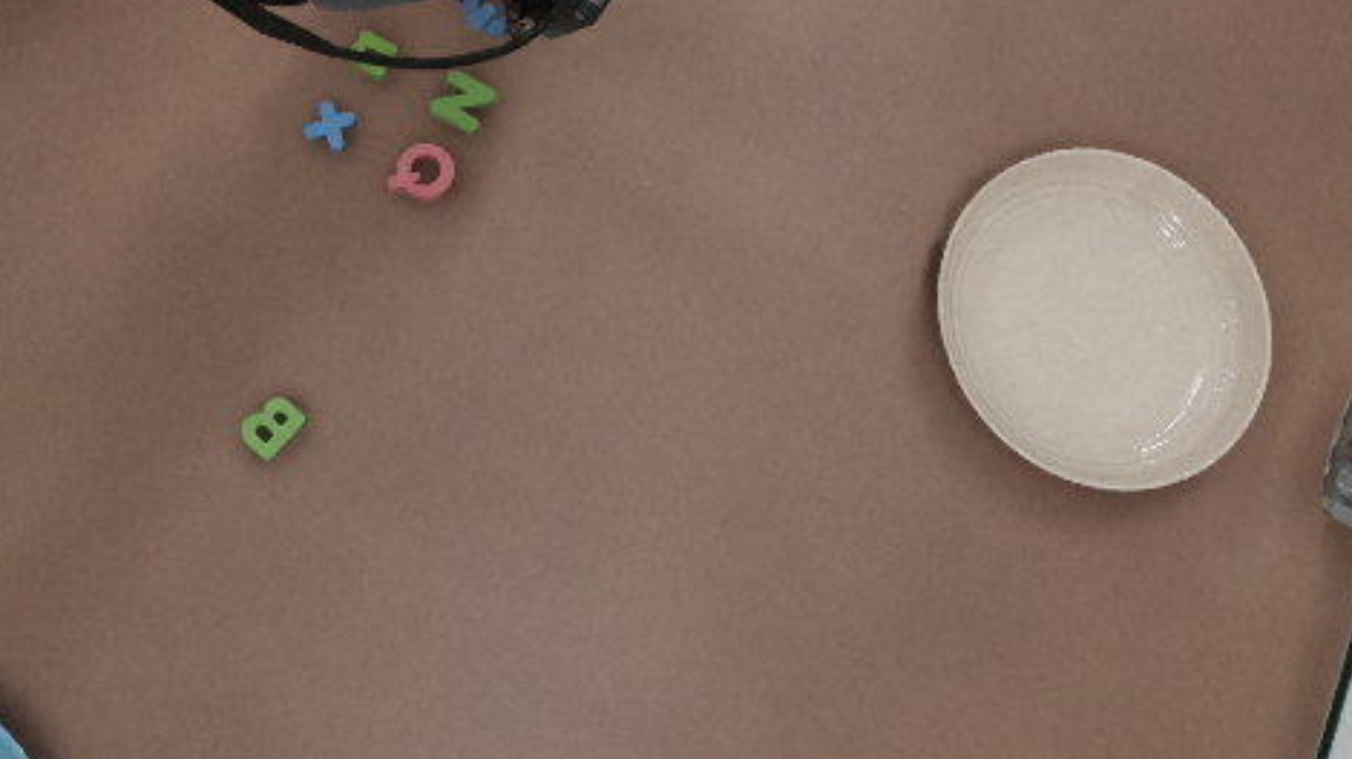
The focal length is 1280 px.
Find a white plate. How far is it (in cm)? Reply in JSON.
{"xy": [1097, 332], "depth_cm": 75.3}
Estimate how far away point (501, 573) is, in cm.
69.1
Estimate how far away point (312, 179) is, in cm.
73.8
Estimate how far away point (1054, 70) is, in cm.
80.2
